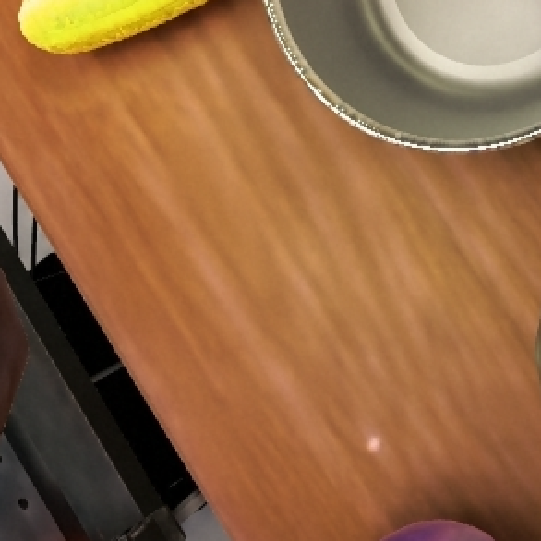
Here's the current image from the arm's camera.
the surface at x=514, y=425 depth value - 28.3cm
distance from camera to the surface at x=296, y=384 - 31.7cm
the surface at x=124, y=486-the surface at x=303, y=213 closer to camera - The surface at x=303, y=213
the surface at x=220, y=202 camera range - 31.7cm
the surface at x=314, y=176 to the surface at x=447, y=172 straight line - 4.9cm
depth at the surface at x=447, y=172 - 27.7cm
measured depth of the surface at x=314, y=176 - 29.8cm
